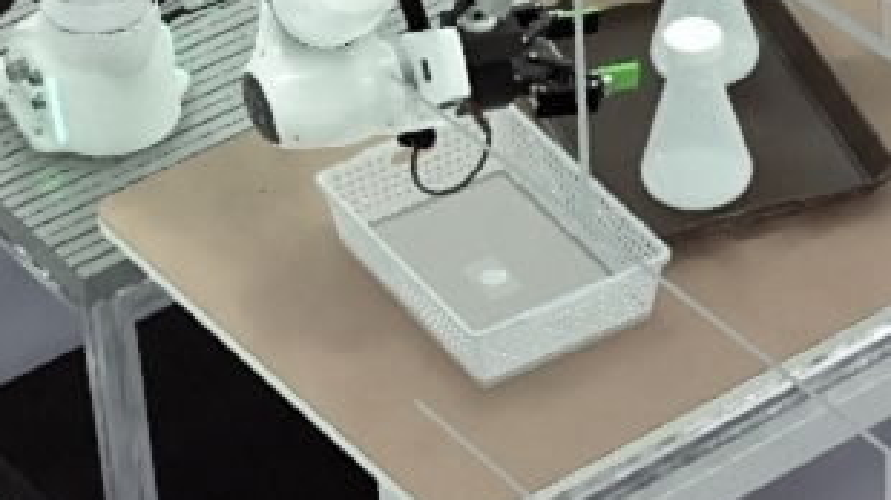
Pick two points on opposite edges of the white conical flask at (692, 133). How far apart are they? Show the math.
Physical size ≈ 8.4 cm
Edges: (649, 133), (740, 133)
Apparent size = 740 - 649 = 91 px
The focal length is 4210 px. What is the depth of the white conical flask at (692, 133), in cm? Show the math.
Distance from the camera = focal length × physical size / apparent size = 4210 × 8.4 / 91 = 388.6 cm
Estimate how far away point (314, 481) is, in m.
4.62
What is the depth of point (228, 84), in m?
4.37
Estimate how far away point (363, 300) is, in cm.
385.7
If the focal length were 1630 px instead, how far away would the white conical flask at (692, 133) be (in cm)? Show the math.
Distance from the camera = focal length × physical size / apparent size = 1630 × 8.4 / 91 = 150.5 cm
